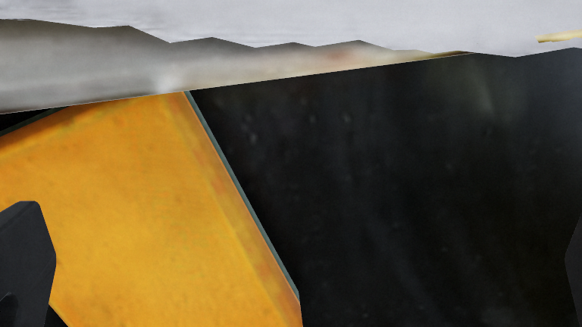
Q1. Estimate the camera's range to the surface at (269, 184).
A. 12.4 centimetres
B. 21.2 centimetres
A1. B. 21.2 centimetres

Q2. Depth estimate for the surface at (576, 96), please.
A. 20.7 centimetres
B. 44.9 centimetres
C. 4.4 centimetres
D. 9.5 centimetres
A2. A. 20.7 centimetres

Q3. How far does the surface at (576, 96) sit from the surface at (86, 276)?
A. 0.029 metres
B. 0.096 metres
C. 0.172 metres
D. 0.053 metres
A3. C. 0.172 metres

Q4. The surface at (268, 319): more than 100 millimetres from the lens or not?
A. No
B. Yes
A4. B. Yes

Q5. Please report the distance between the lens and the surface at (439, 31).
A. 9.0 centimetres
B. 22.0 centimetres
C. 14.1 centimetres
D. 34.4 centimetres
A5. C. 14.1 centimetres

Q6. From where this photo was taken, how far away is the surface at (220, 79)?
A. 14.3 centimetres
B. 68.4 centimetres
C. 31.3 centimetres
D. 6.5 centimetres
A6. A. 14.3 centimetres

